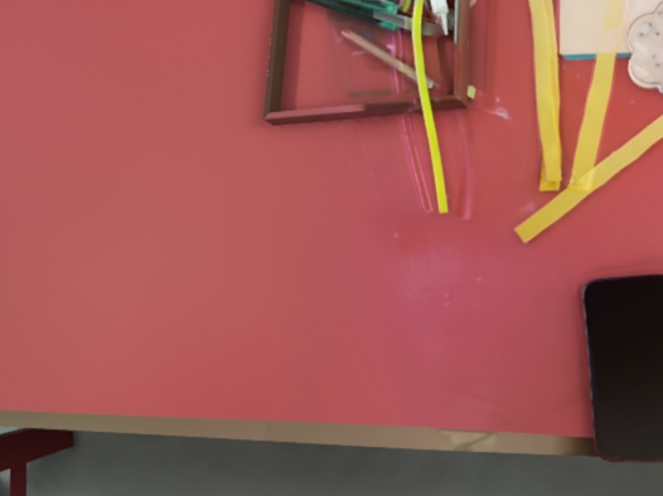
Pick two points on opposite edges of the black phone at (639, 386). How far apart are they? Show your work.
Physical size ≈ 16.9 cm
Opposite edges: (631, 275), (646, 463)
Size in pixels = √((646 − 631)² + (463 − 275)²) = 189 px
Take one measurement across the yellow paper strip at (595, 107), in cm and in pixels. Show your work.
Physical size ≈ 13.2 cm
Opposite edges: (580, 177), (608, 53)
Size in pixels = √((608 − 580)² + (177 − 53)²) = 127 px
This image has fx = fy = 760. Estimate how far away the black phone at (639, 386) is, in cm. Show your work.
Distance = focal length × physical size / size in pixels = 760 × 16.9 / 189 = 68.0 cm
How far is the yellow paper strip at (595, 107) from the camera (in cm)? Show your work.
Distance = focal length × physical size / size in pixels = 760 × 13.2 / 127 = 79.0 cm
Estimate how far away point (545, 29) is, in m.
0.797
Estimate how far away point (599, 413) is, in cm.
69.9
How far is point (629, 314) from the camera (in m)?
0.710
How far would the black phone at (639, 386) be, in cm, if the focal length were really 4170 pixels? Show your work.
Distance = focal length × physical size / size in pixels = 4170 × 16.9 / 189 = 372.9 cm
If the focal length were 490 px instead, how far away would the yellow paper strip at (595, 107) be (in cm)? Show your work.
Distance = focal length × physical size / size in pixels = 490 × 13.2 / 127 = 50.9 cm
